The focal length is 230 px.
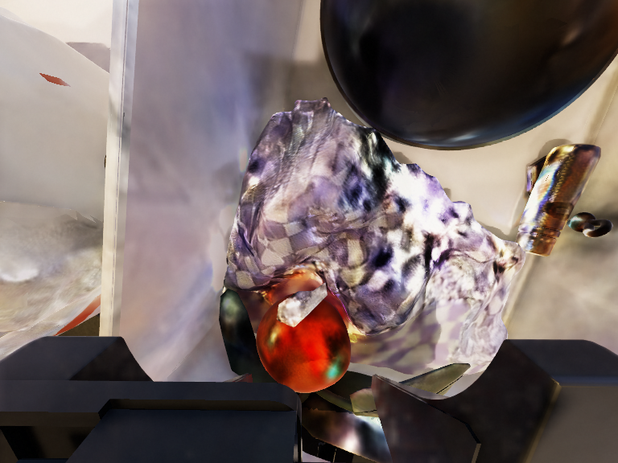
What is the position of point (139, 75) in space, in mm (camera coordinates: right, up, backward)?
(-67, 62, -89)

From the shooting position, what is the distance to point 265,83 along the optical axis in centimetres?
18.0

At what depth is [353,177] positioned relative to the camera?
141mm

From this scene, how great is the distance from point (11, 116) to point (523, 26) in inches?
13.67

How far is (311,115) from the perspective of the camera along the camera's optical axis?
178mm

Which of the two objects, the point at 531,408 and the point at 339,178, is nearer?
the point at 531,408

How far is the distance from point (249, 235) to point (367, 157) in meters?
0.096

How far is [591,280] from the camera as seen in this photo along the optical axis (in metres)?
0.168

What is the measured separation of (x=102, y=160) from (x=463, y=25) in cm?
31.7

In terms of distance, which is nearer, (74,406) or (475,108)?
(74,406)

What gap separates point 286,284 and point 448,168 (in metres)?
0.184

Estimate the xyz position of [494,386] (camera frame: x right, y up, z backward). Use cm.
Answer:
(4.2, -3.5, -5.1)

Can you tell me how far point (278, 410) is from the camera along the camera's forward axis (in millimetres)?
35

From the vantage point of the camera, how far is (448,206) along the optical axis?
0.580ft

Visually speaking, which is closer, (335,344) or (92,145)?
(335,344)

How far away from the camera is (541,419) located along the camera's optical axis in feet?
0.137

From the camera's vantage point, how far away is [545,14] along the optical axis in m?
0.160

